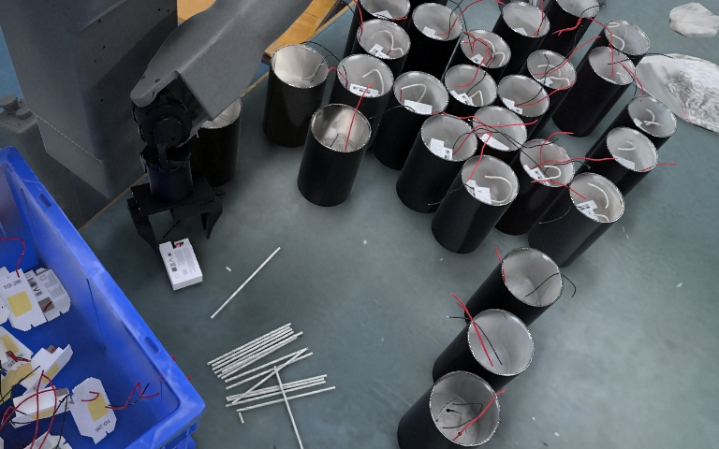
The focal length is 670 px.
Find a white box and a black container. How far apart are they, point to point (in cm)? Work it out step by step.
White box: pixel (185, 267), depth ≈ 100.2 cm
Black container: pixel (530, 295), depth ≈ 104.4 cm
Gap across the image ≈ 52.9 cm
Depth gap = 104.4 - 100.2 = 4.2 cm
Total distance = √(gap across the image² + depth gap²) = √(52.9² + 4.2²) = 53.1 cm
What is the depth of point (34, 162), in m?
1.34
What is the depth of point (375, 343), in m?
1.02
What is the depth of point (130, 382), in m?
0.91
